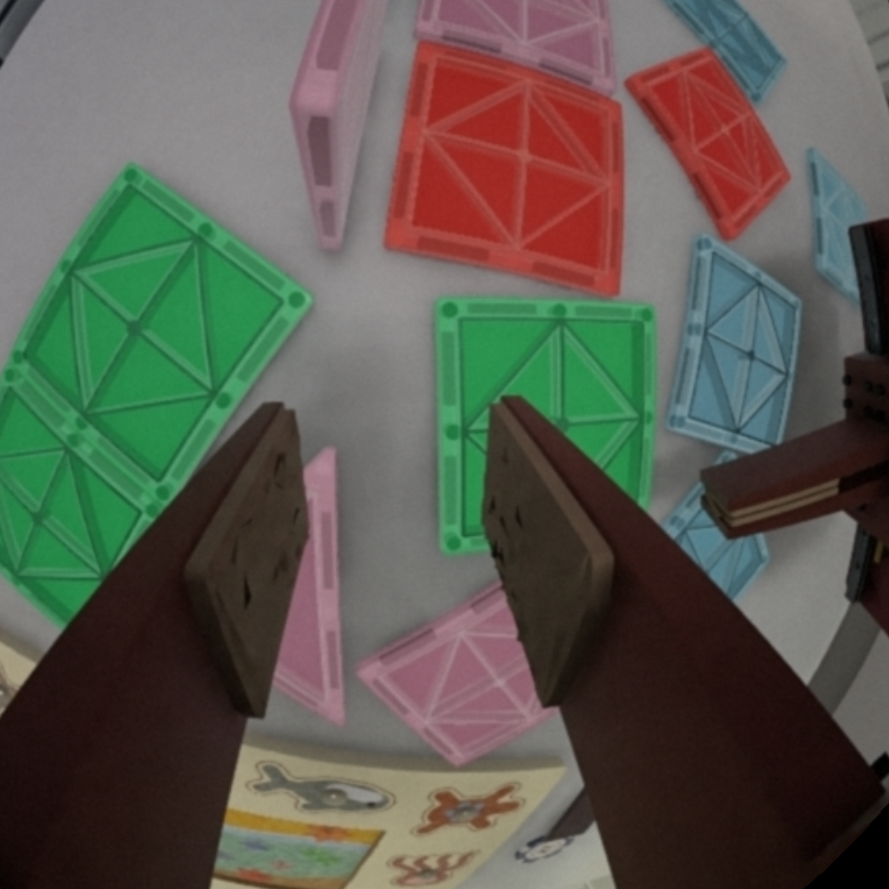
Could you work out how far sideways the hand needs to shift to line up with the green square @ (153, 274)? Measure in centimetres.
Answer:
6.6 centimetres to the left
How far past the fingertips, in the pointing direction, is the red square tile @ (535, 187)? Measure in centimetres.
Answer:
6.6 centimetres
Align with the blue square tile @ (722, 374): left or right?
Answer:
right
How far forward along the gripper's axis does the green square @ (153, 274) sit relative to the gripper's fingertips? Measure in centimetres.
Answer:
5.0 centimetres
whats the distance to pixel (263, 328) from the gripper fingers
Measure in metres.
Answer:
0.061 metres
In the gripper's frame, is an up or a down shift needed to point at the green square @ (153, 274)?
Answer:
up
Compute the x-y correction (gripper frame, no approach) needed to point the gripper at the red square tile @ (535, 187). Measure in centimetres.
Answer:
4.3 centimetres to the right / 5.6 centimetres up
